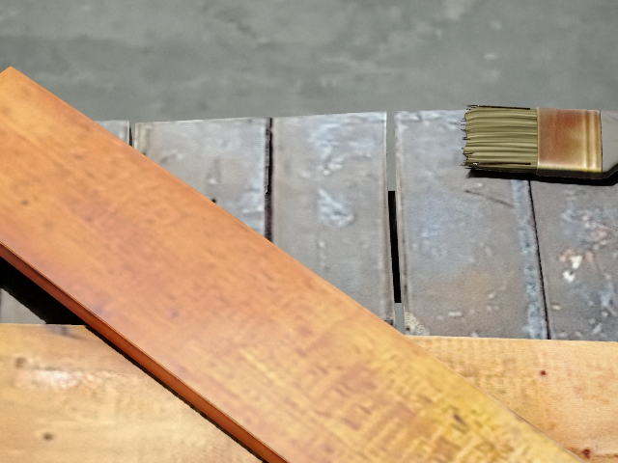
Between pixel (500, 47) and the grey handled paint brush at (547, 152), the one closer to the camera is the grey handled paint brush at (547, 152).
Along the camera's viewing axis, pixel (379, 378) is 89 cm out.
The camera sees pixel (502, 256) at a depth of 100 cm.
